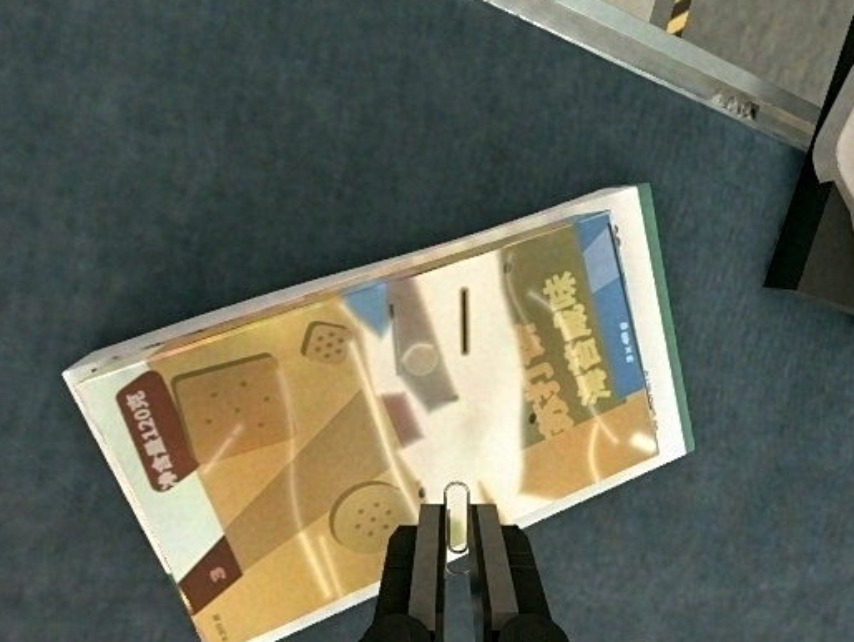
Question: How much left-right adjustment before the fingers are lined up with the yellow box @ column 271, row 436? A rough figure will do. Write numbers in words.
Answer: left five centimetres

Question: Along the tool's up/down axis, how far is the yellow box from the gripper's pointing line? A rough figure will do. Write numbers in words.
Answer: up two centimetres

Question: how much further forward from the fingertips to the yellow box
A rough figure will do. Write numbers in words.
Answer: two centimetres

